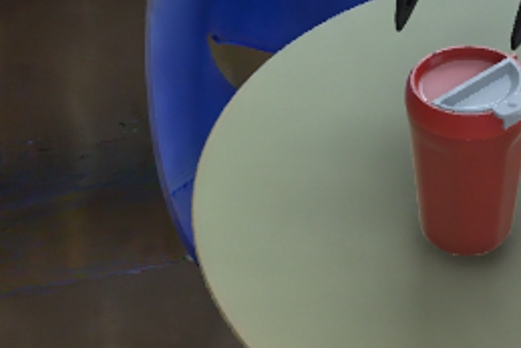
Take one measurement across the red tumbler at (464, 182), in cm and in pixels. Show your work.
Physical size ~ 7.3 cm
Edges: (414, 182), (518, 184)
Size in the image = sqrt((518 - 414)**2 + (184 - 182)**2) = 104 px
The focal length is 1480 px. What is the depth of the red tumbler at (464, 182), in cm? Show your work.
Distance from the camera = focal length * physical size / size in the image = 1480 * 7.3 / 104 = 103.9 cm
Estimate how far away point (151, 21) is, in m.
1.43
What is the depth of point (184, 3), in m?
1.47
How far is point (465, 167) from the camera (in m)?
1.01
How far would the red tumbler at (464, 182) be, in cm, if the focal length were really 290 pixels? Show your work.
Distance from the camera = focal length * physical size / size in the image = 290 * 7.3 / 104 = 20.4 cm
